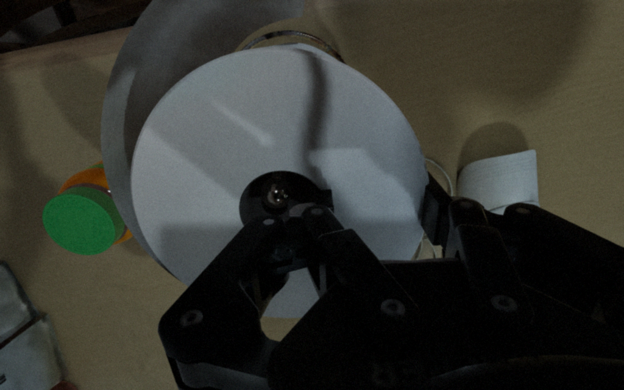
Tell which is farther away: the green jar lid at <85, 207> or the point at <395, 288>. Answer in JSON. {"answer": "green jar lid at <85, 207>"}
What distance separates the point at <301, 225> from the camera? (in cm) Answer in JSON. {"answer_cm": 12.5}
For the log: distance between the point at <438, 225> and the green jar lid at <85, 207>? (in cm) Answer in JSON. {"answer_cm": 32.6}
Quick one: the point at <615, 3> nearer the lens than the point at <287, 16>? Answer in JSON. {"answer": false}
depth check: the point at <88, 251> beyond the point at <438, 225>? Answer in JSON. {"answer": true}
